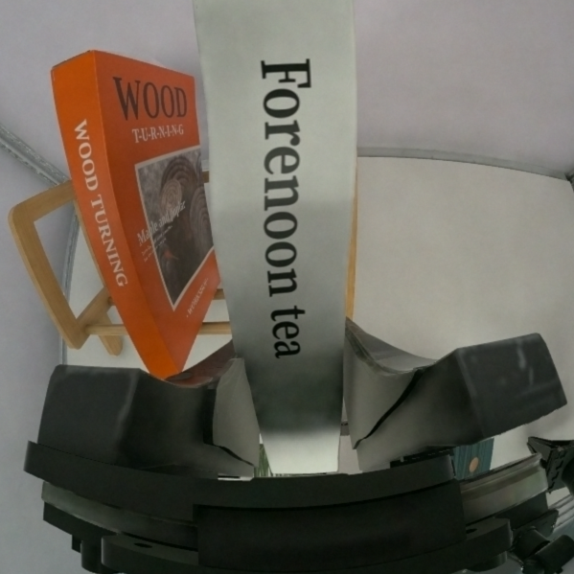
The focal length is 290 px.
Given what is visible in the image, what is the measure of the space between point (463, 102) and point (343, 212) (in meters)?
0.45

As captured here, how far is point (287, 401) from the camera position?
0.11 meters

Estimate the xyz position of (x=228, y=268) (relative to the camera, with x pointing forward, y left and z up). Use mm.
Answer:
(80, 16, 5)

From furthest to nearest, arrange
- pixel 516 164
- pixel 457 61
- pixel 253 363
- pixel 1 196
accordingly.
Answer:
pixel 516 164 → pixel 1 196 → pixel 457 61 → pixel 253 363

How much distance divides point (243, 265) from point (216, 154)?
0.103 feet

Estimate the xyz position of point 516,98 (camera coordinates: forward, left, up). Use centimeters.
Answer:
(28.1, -36.8, 30.6)

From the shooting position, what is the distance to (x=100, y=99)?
12.0cm

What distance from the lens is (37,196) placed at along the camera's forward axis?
9.21 inches

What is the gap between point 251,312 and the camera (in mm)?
87

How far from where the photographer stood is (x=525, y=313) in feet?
1.20

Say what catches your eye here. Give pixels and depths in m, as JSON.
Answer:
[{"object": "wooden shelf", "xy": [27, 216], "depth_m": 0.221}, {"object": "white book", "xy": [288, 236], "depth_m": 0.076}, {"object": "orange book", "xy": [153, 165], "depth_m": 0.202}]

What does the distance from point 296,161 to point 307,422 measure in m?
0.10

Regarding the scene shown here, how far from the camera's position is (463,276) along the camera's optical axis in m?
0.39

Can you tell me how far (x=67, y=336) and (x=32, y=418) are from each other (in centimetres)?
29.0

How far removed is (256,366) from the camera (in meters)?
0.10

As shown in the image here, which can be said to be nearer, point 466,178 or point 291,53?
point 291,53

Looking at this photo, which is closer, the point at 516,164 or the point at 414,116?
the point at 414,116

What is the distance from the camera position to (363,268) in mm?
405
